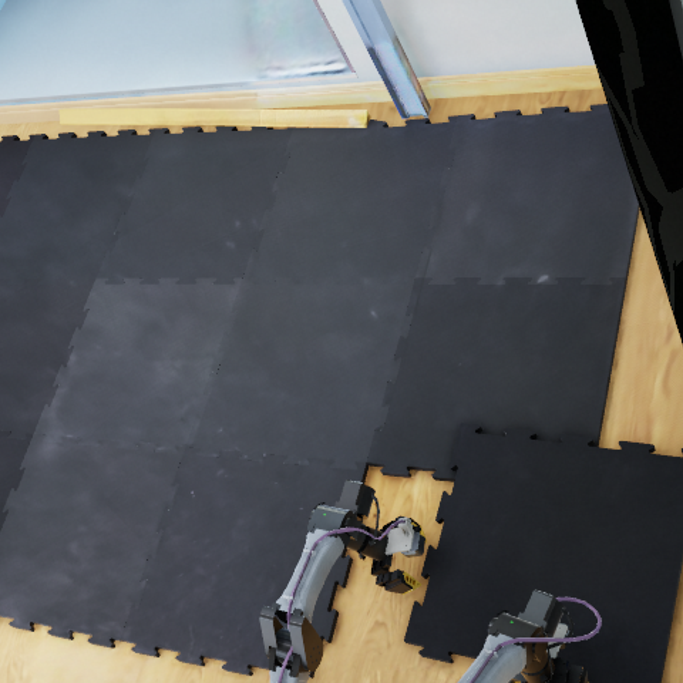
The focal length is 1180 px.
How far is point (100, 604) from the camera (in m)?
2.70
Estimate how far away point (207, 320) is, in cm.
300.9
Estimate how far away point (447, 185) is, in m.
2.89
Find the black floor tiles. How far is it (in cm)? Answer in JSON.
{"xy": [497, 339], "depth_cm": 259.6}
